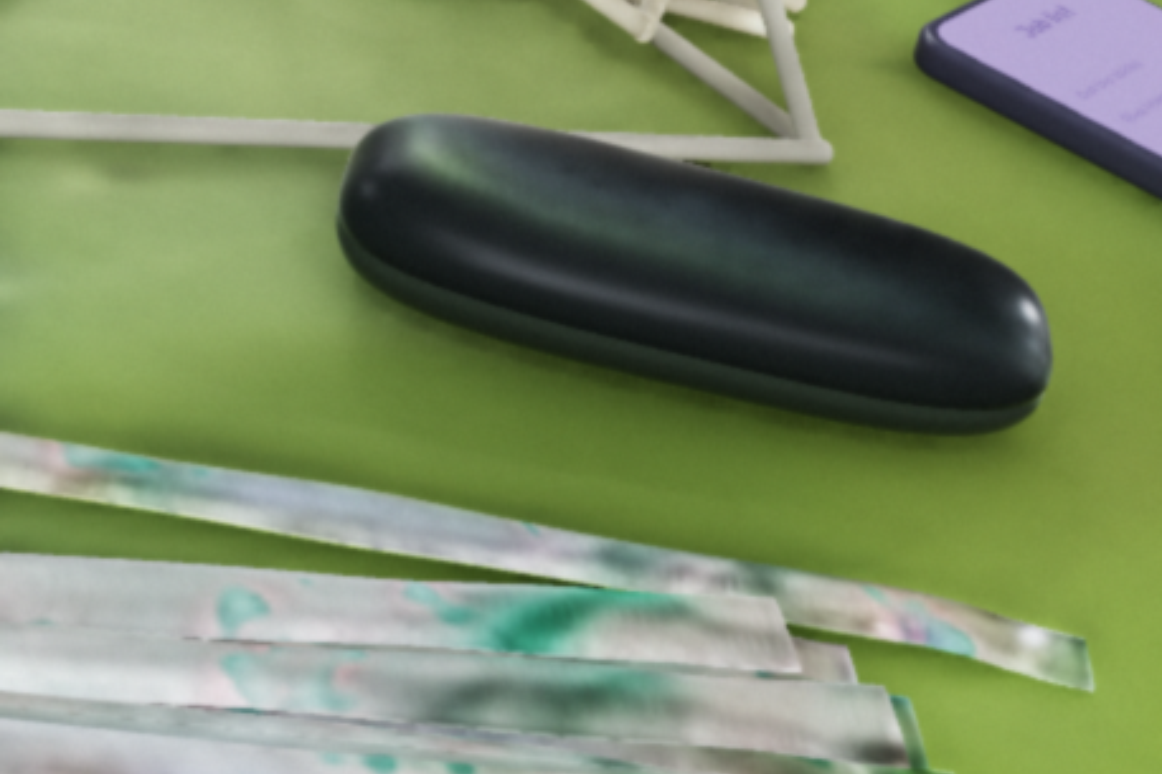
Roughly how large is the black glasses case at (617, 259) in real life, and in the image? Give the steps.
Real size ≈ 12.8 cm
Edge pixels: (340, 190), (1052, 368)
Size in pixels = √((1052 - 340)² + (368 - 190)²) = 734 px
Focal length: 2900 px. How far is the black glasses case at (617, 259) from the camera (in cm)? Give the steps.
Distance from the camera = focal length · real size / size in pixels = 2900 · 12.8 / 734 = 50.6 cm
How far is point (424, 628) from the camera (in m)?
0.430
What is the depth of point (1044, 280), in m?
0.583
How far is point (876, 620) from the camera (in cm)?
47.1
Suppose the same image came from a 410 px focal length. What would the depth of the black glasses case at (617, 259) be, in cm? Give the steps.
Distance from the camera = focal length · real size / size in pixels = 410 · 12.8 / 734 = 7.1 cm
